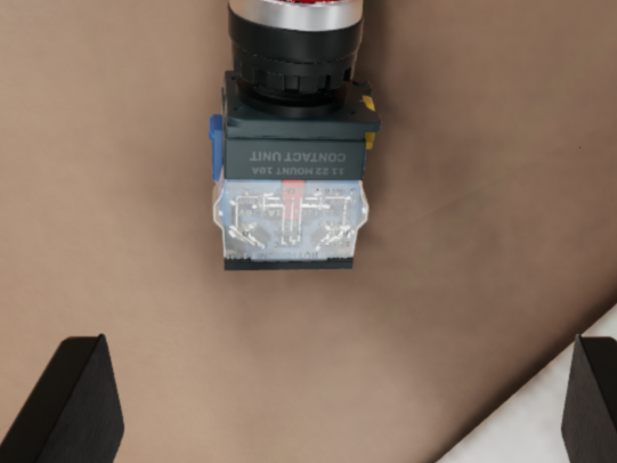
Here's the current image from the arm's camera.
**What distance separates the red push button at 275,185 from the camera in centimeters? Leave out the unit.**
18.0

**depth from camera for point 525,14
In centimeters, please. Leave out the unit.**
20.0

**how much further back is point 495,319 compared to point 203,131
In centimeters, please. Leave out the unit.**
4.2

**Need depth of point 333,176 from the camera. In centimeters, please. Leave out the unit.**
18.0

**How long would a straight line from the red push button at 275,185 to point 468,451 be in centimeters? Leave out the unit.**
12.6

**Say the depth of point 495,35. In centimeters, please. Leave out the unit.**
20.2

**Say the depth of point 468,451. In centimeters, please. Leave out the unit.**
25.1

